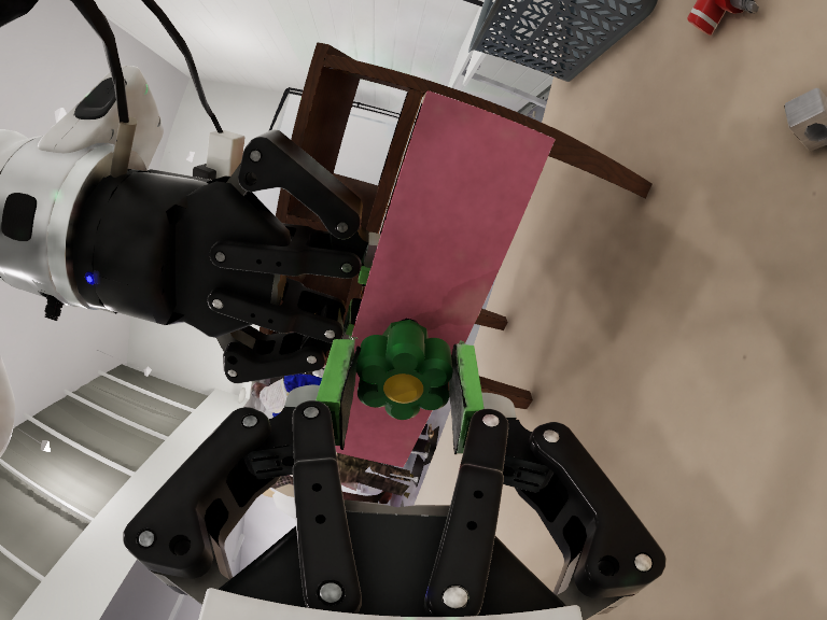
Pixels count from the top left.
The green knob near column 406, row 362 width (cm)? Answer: 3.5 cm.
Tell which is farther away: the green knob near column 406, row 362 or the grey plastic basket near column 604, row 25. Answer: The grey plastic basket.
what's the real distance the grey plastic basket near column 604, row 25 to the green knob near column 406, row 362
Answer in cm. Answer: 43.5 cm.
